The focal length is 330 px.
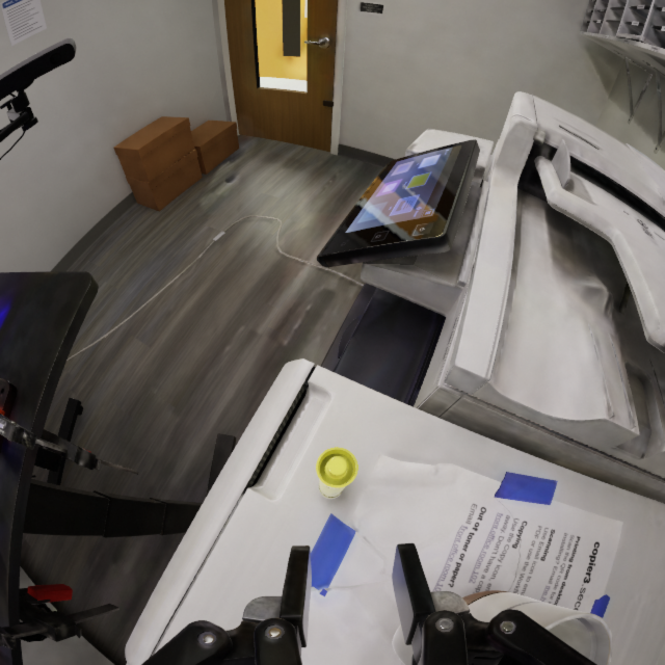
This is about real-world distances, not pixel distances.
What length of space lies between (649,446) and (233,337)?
1.451 metres

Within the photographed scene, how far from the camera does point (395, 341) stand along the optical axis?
0.477 m

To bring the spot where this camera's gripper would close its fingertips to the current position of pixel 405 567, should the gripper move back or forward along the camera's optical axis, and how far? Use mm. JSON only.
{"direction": "back", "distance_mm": 17}

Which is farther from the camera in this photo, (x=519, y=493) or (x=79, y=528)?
(x=79, y=528)

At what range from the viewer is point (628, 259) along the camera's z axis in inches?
8.15

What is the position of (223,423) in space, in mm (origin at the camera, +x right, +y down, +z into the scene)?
(-436, 365, 1226)

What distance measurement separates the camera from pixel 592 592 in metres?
0.164

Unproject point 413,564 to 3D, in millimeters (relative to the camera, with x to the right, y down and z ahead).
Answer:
(29, 83, 93)

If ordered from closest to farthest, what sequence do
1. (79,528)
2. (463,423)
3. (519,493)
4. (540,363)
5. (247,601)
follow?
(247,601) < (519,493) < (540,363) < (463,423) < (79,528)

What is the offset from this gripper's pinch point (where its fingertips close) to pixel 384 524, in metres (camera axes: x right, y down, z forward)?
(0.032, 0.054, 0.108)

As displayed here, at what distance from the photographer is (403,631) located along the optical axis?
78mm

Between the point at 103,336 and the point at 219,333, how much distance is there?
65.9 centimetres

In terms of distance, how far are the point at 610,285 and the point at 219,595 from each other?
54.6 centimetres

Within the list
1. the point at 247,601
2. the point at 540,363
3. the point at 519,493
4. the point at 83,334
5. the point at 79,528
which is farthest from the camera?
the point at 83,334

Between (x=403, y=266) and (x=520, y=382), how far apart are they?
198 mm

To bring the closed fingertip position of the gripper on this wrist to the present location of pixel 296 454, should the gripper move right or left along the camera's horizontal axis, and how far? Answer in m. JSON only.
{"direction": "left", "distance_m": 0.038}

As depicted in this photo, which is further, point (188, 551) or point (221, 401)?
point (221, 401)

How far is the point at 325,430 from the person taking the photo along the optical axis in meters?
0.256

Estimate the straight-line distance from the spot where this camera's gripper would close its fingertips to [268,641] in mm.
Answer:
57

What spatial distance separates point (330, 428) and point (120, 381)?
143.0 centimetres

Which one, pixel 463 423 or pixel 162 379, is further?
pixel 162 379

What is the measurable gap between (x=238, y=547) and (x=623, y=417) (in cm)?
32.9

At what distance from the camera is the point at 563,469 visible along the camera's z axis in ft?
0.766

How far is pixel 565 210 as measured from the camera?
0.262 metres

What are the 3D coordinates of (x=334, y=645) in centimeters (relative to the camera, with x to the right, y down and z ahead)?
(0.1, 22.9, 16.0)

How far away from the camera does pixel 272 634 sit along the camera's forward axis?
0.061 meters

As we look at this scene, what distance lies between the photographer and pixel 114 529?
408mm
